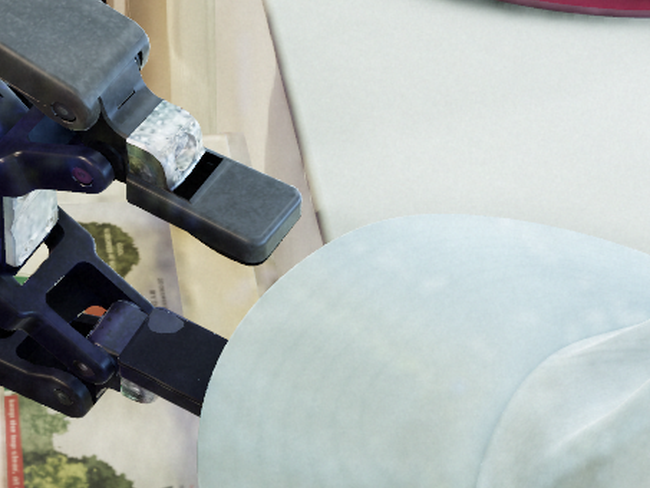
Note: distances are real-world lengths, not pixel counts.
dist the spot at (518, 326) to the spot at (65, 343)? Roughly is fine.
12 cm

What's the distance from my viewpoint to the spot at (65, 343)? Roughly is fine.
48 cm

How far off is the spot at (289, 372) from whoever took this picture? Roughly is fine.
45 cm

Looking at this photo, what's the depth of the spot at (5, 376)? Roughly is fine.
51 cm

